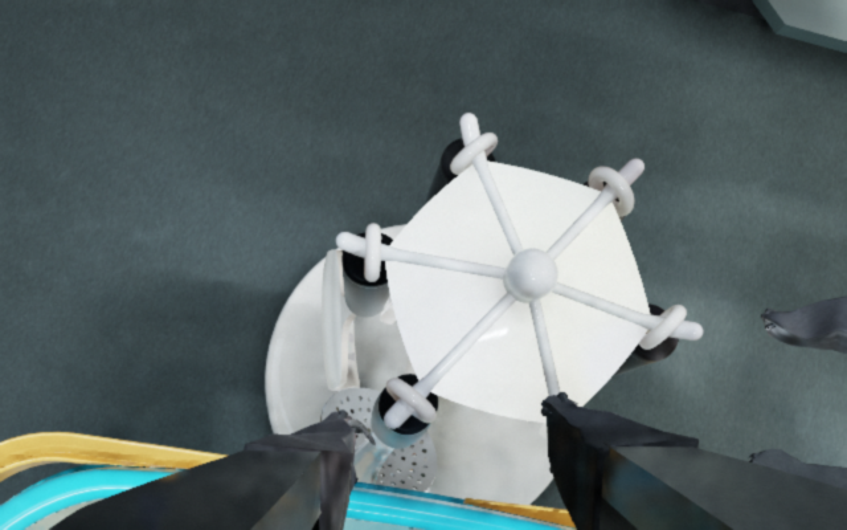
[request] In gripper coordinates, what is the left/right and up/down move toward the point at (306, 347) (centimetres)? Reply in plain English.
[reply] Move the gripper 5.7 centimeters left and 8.4 centimeters down.
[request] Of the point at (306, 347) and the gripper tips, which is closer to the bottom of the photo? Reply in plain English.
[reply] The gripper tips are closer to the bottom edge than the point at (306, 347).
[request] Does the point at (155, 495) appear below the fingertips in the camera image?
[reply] Yes.
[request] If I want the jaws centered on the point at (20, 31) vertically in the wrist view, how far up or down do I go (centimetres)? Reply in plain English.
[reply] 3.9 centimeters up.
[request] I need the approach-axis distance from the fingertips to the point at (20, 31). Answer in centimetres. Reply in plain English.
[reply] Roughly 27.9 centimeters.
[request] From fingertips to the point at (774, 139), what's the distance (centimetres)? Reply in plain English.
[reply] The gap is 33.7 centimeters.
